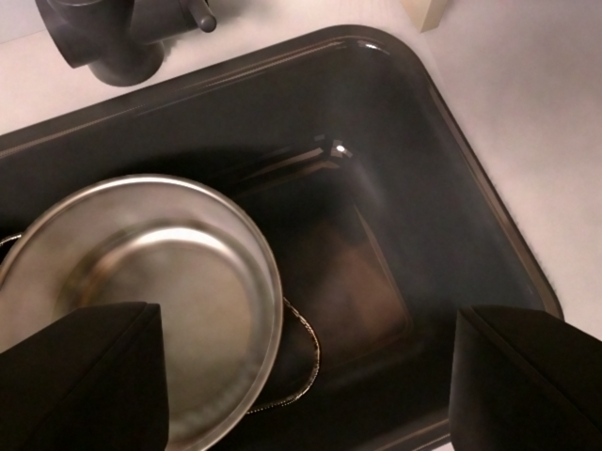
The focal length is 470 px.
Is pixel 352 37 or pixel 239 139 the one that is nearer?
pixel 352 37

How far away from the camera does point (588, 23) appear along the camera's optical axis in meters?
0.221

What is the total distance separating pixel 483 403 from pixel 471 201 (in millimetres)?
143

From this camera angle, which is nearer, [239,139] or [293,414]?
[293,414]

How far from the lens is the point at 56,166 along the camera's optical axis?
0.211 m

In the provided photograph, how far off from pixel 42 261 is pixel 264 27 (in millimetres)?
148

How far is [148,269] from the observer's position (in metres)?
0.244

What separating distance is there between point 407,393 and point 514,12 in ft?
0.601

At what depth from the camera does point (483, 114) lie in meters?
0.206

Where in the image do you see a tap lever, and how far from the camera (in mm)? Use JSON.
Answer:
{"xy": [192, 12], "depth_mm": 182}

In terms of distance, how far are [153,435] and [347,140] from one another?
8.41 inches

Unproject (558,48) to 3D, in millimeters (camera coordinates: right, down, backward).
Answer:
(119, -82, -216)

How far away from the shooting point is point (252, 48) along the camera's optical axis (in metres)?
0.218

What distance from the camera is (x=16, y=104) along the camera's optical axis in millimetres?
209

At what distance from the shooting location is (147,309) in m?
0.067

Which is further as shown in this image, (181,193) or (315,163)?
(315,163)

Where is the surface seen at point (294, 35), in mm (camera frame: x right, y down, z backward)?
(-3, -90, -220)

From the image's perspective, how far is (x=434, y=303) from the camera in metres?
0.232
